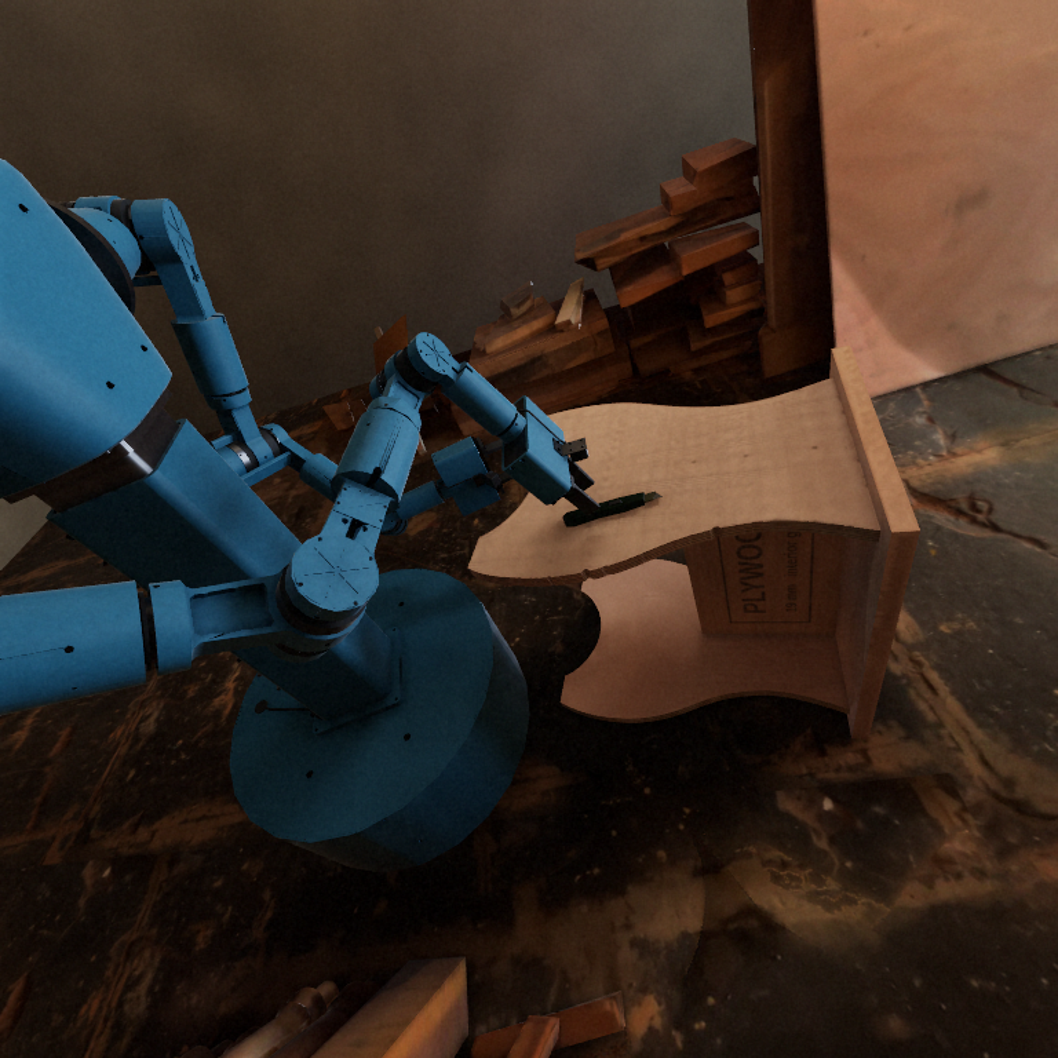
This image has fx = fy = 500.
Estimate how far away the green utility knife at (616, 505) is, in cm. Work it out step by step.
Physical span ≈ 14.8 cm
Opposite edges: (563, 521), (658, 494)
Span in the image = √((658 − 563)² + (521 − 494)²) = 99 px
Depth = focal length × physical span / span in the image = 500 × 14.8 / 99 = 74.7 cm
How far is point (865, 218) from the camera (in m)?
1.282
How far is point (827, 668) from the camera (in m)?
0.974
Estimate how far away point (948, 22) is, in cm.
110.8
